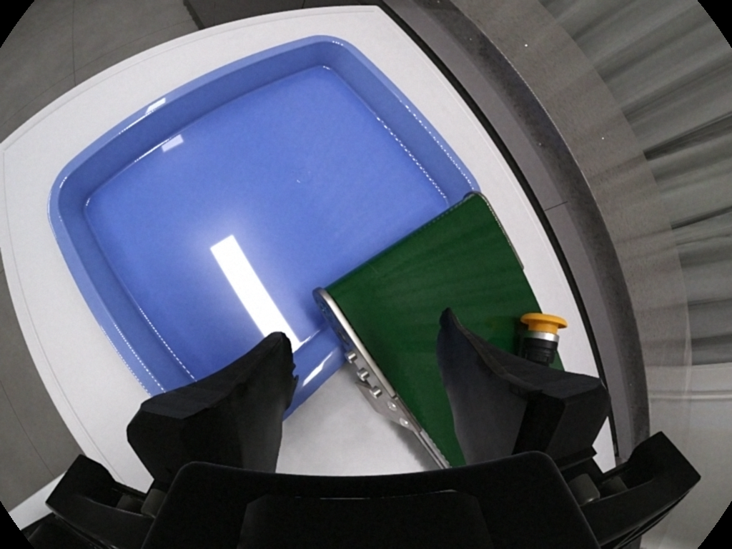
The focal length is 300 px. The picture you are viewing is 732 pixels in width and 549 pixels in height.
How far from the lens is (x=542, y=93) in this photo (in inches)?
10.29

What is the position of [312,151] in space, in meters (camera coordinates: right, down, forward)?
(-0.046, -0.107, 0.240)

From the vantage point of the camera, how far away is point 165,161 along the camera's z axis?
0.19 meters

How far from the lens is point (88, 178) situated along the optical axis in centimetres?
15.0

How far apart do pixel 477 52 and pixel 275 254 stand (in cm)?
32.7

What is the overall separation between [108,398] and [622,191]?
2.124ft

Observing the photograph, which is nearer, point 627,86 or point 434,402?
point 434,402

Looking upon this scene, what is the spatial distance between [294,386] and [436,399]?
10.4 centimetres

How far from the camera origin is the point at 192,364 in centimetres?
17.8

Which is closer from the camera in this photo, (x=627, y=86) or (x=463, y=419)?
(x=463, y=419)

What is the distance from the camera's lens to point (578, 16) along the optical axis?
425mm

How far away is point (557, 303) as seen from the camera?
1.110 feet

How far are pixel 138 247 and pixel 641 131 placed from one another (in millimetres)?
1086

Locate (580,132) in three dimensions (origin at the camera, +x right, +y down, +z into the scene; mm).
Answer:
(279, -185, 285)

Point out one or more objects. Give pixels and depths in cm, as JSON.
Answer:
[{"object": "push button", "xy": [540, 337], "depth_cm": 17.9}]

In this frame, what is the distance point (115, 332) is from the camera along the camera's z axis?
0.449 ft

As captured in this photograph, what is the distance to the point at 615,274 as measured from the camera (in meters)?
0.28

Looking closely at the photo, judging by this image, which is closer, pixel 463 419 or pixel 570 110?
pixel 463 419
